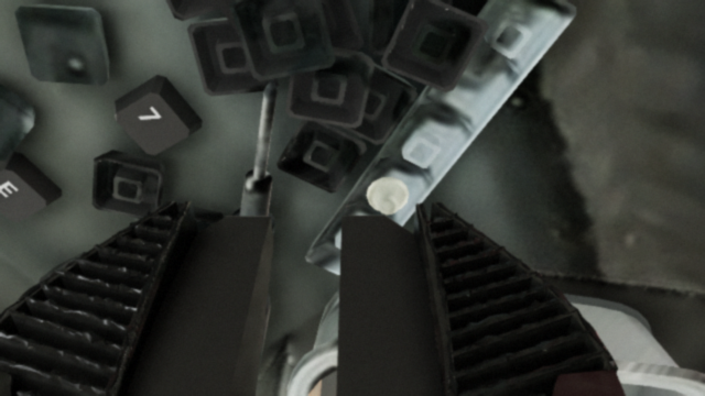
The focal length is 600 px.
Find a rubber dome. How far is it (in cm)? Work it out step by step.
Position in the image: (387, 198)
Edges: (374, 207), (402, 180)
Size in pixels = √((402 - 374)² + (207 - 180)²) = 39 px
Real size ≈ 1.0 cm
Depth = focal length · real size / size in pixels = 600 · 1.0 / 39 = 15.4 cm
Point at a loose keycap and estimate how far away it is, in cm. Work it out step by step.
Position in the image: (62, 58)
Edges: (22, 41), (106, 47)
Size in pixels = √((106 - 22)² + (47 - 41)²) = 84 px
Real size ≈ 1.8 cm
Depth = focal length · real size / size in pixels = 600 · 1.8 / 84 = 12.9 cm
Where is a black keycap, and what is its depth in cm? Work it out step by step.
Position in the image: (138, 112)
Edges: (133, 89), (177, 142)
Size in pixels = √((177 - 133)² + (142 - 89)²) = 69 px
Real size ≈ 1.6 cm
Depth = focal length · real size / size in pixels = 600 · 1.6 / 69 = 13.9 cm
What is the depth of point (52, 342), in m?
0.09
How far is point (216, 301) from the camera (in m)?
0.10
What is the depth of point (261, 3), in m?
0.12
